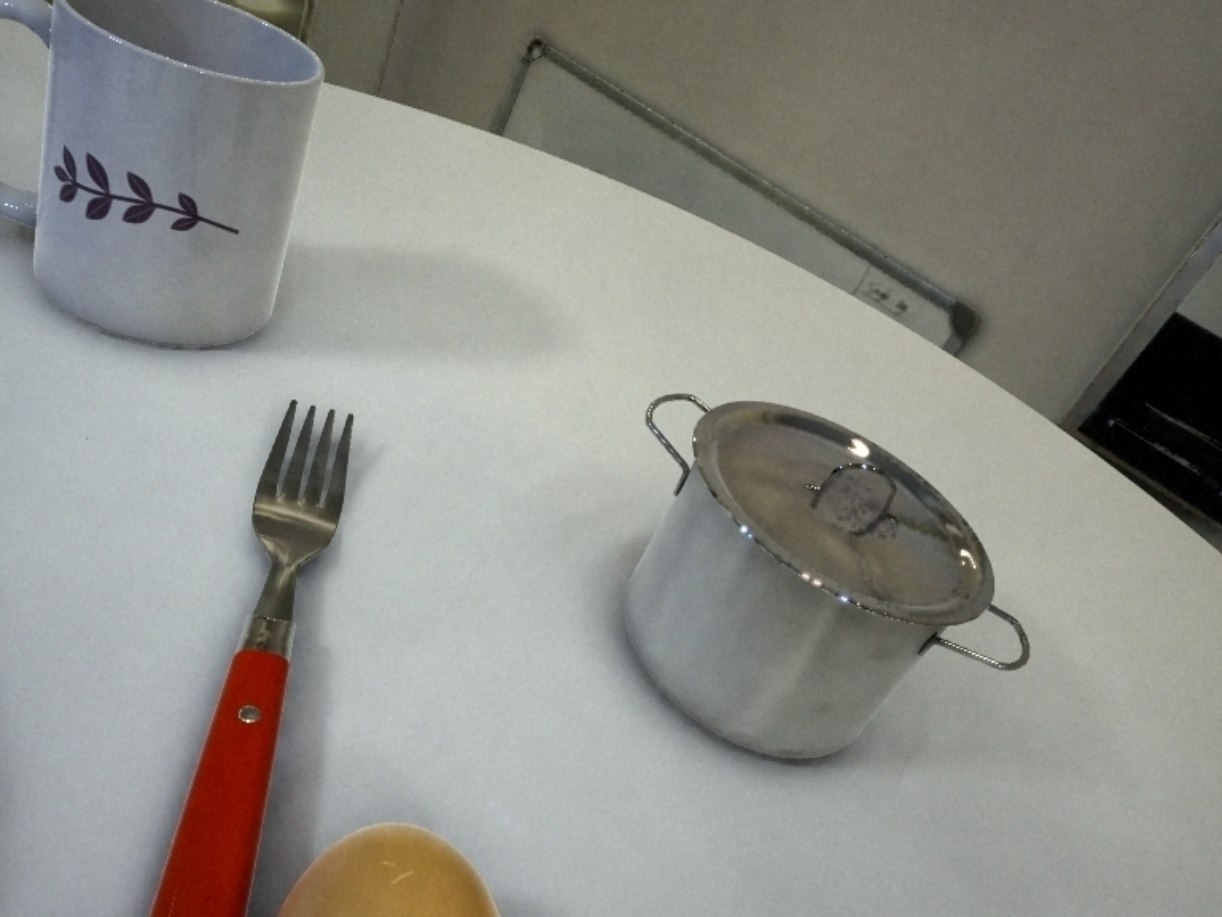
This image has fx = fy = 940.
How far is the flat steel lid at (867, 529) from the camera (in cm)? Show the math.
True span ≈ 9.8 cm
Opposite edges: (700, 418), (987, 609)
Apparent span = sqrt((987 - 700)^2 + (609 - 418)^2) = 345 px
Distance = focal length * true span / apparent span = 940 * 9.8 / 345 = 26.7 cm
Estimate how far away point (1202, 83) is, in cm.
110.7
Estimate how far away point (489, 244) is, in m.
0.512
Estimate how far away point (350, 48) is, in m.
1.679
